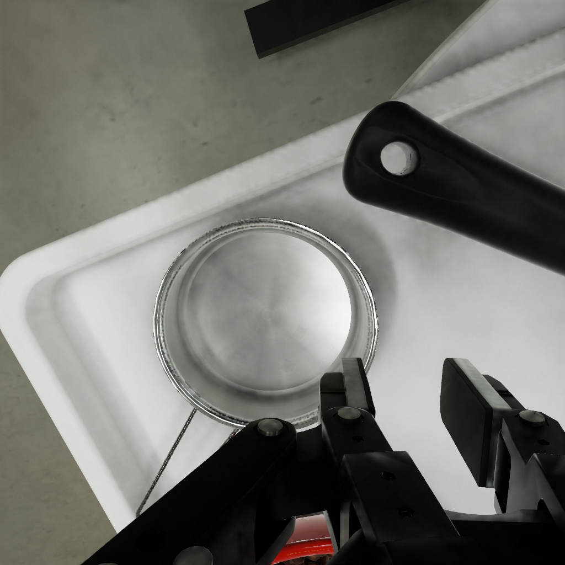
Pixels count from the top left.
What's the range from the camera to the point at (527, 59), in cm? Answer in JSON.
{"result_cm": 19.0}
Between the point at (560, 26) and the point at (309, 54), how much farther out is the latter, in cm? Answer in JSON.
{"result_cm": 68.4}
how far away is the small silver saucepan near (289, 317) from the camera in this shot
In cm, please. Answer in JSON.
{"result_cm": 24.3}
